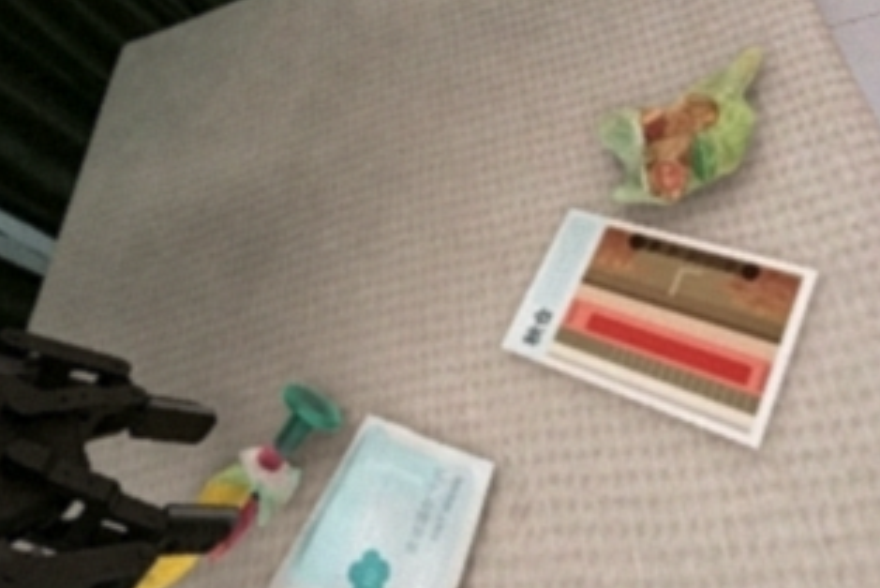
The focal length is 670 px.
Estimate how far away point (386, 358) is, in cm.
39.3
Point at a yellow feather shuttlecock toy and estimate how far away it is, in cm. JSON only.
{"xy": [262, 474], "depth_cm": 35.3}
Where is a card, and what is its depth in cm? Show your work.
Position in the image: (693, 339)
Edges: (542, 262), (786, 360)
Apparent size = √((786 − 542)² + (360 − 262)²) = 263 px
Actual size ≈ 13.8 cm
Distance from the camera = focal length × actual size ÷ apparent size = 670 × 13.8 ÷ 263 = 35.2 cm
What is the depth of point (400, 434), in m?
0.361
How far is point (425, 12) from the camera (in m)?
0.538
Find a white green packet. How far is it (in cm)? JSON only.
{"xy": [392, 527], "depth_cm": 32.8}
